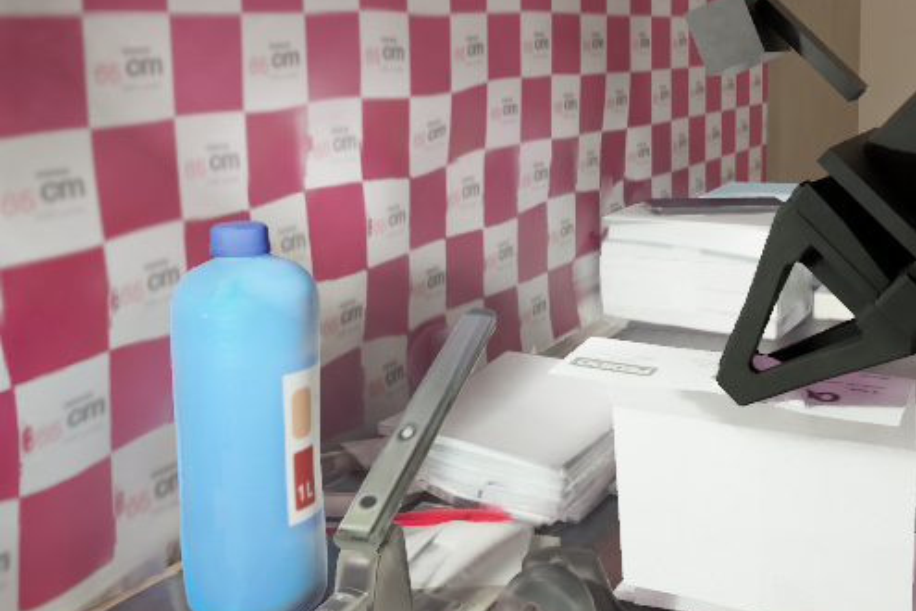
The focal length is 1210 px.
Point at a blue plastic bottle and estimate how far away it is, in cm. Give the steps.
Pixel: (247, 526)
Edge pixels: (176, 444), (320, 439)
Size in the image = √((320 − 176)² + (444 − 439)²) = 144 px
True size ≈ 7.6 cm
Depth = focal length × true size / size in the image = 1210 × 7.6 / 144 = 63.9 cm
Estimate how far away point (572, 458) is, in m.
0.82
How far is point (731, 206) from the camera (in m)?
1.34
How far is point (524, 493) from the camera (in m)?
0.81
